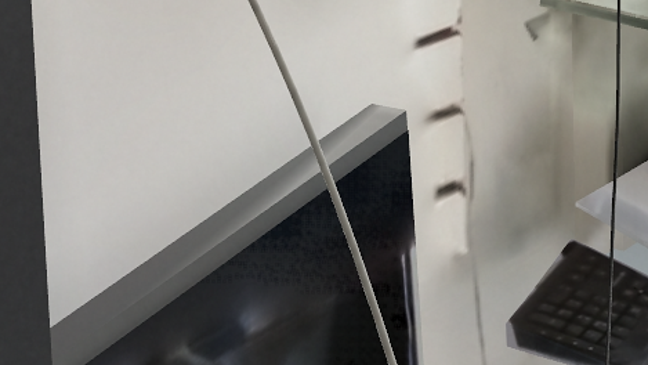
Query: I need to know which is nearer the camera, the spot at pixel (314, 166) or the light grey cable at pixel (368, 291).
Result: the light grey cable at pixel (368, 291)
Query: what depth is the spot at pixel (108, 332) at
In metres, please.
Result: roughly 2.22 m
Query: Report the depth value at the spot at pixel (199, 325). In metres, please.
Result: roughly 2.30 m
